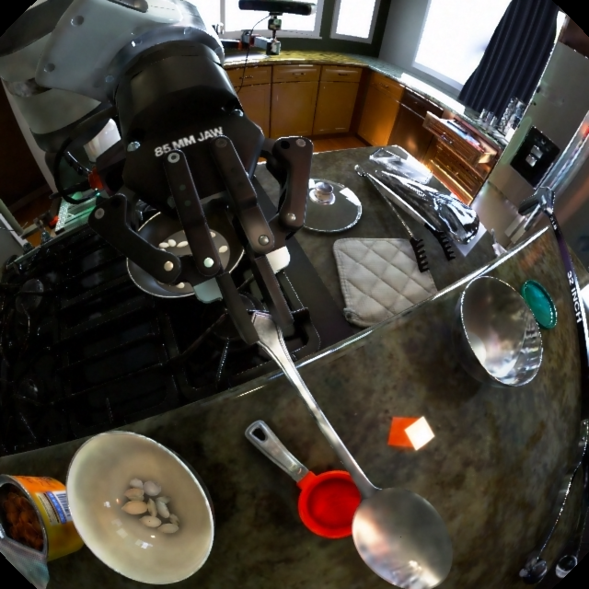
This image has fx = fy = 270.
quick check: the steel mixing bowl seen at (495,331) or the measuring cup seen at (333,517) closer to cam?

The measuring cup.

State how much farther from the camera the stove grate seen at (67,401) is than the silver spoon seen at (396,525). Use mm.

Around 204 millimetres.

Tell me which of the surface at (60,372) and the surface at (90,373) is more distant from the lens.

The surface at (90,373).

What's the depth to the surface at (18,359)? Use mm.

Around 295 millimetres.

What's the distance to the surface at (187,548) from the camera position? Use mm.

Around 126 millimetres.

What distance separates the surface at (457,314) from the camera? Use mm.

Around 221 millimetres.

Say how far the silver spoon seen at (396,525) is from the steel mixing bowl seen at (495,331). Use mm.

Around 270 millimetres.

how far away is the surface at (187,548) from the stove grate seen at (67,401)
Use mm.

Around 316 millimetres.

